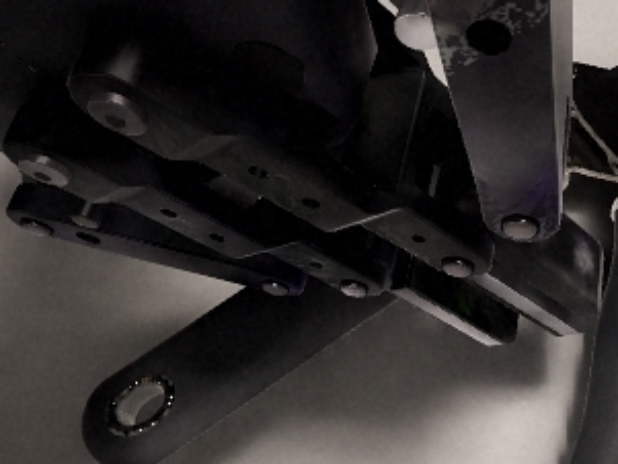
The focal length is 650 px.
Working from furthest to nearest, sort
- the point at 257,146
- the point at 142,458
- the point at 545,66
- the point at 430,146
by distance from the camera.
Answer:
the point at 142,458, the point at 430,146, the point at 257,146, the point at 545,66

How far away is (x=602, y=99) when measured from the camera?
184 mm

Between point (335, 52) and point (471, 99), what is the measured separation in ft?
0.07

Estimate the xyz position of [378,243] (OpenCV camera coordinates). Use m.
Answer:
(0.015, 0.002, 0.132)

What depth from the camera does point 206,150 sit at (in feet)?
0.30

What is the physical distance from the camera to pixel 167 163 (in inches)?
4.41

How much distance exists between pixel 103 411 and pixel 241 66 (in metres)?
0.10

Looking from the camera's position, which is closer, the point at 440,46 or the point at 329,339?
the point at 440,46

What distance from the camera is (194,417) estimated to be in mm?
150

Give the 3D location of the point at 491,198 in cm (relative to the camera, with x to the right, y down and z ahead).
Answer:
(2.6, -0.5, 9.1)

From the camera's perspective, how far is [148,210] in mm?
115

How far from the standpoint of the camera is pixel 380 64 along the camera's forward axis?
0.11 meters

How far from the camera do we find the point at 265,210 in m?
0.12

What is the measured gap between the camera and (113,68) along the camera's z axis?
79 millimetres

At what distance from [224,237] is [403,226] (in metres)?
0.03

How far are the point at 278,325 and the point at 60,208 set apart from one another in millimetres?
49

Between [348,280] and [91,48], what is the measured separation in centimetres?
6.6

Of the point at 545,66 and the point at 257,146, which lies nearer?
the point at 545,66

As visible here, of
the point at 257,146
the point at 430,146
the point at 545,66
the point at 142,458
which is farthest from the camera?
the point at 142,458

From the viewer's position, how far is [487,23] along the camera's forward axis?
68 millimetres

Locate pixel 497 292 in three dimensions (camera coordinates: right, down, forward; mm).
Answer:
(37, 12, 124)
